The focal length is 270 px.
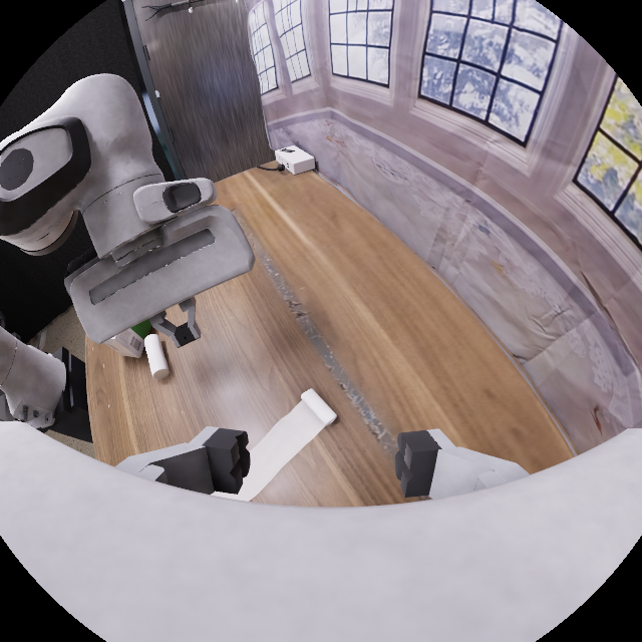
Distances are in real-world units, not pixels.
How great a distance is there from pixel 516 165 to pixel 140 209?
0.385 m

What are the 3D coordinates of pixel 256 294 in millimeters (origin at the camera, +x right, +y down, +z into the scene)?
(-117, -48, 471)

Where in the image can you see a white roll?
[150,348]

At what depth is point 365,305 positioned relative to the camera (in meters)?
0.444

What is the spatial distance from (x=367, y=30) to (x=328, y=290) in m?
0.470

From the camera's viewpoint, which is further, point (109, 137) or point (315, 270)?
point (315, 270)

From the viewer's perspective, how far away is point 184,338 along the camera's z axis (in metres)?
0.252

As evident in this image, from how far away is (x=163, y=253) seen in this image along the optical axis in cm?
20.7

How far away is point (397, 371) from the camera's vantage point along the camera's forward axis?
1.247ft

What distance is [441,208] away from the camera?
0.370m

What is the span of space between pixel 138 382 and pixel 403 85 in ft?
2.133

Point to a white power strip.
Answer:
[306,161]

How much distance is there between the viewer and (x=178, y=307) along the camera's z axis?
0.469 metres

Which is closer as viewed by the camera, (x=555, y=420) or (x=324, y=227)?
(x=555, y=420)

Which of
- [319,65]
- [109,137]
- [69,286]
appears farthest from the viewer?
[319,65]

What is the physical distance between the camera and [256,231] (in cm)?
56.6

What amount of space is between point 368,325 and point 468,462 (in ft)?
1.216

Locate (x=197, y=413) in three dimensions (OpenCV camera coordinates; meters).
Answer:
(-0.190, 0.142, 0.361)

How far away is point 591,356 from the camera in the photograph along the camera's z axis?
0.721ft
